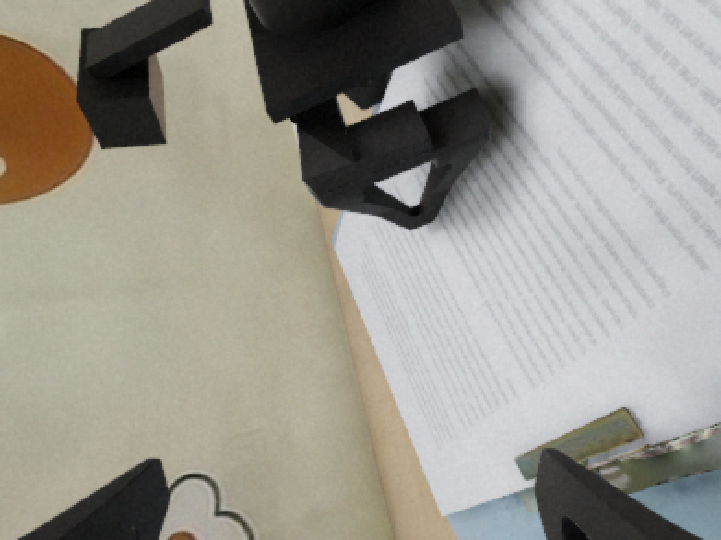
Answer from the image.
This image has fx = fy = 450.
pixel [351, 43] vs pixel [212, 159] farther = Pixel [212, 159].
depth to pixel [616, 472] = 13.0 centimetres.
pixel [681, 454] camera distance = 11.2 centimetres.
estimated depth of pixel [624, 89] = 12.9 centimetres.
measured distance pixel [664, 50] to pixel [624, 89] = 1.2 centimetres.
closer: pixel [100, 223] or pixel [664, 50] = Pixel [664, 50].
